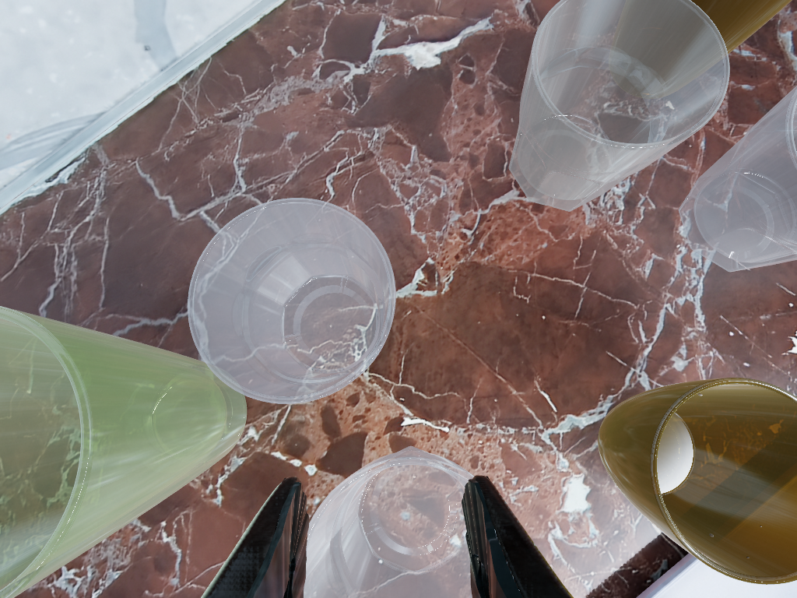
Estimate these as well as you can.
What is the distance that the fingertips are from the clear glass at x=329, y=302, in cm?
roughly 16.6 cm

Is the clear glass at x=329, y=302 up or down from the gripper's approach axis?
To aim directly at the clear glass at x=329, y=302, the end effector must shift, in its own frame, down.

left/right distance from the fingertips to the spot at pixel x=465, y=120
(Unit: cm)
Roughly 5.2 cm to the right for the spot at pixel x=465, y=120.

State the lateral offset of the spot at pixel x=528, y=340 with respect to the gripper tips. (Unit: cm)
It comes to 8.2 cm to the right.

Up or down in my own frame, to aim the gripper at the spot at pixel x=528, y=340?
To aim directly at the spot at pixel x=528, y=340, the end effector must shift, in its own frame, down.

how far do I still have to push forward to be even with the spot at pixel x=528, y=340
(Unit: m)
Roughly 0.146 m ahead of the tips.

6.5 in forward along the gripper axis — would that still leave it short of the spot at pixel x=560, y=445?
no

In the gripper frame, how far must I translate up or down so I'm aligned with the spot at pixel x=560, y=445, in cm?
The TCP, moving up or down in the gripper's frame to center on the spot at pixel x=560, y=445, needs to go 10.0 cm down.

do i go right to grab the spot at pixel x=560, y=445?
yes

